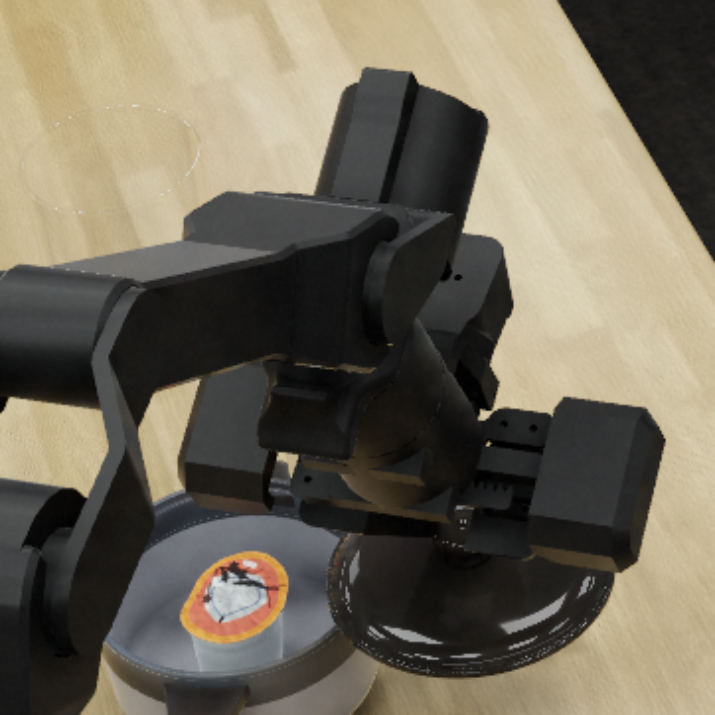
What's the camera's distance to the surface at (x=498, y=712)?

143 centimeters.

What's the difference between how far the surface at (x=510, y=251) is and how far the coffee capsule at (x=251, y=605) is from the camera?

25 centimeters.

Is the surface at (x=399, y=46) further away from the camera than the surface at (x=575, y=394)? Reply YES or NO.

YES.

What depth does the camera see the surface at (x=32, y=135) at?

180 centimeters.

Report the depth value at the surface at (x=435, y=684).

144 centimeters.

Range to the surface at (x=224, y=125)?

179 centimeters.

